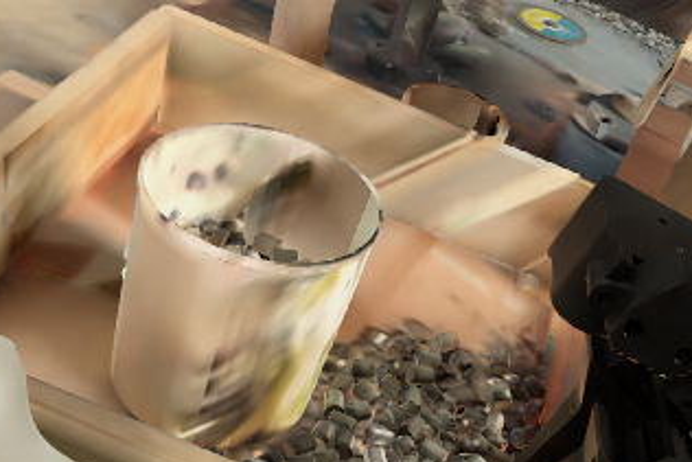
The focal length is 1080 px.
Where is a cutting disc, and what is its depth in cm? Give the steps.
Pixel: (568, 27)
Opposite edges: (514, 13), (586, 37)
Size in pixels = √((586 − 514)² + (37 − 13)²) = 76 px
Actual size ≈ 7.0 cm
Distance from the camera = focal length × actual size / size in pixels = 1080 × 7.0 / 76 = 99.5 cm
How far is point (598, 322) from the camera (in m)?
0.329
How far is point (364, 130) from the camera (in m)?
0.619
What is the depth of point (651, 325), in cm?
30.6
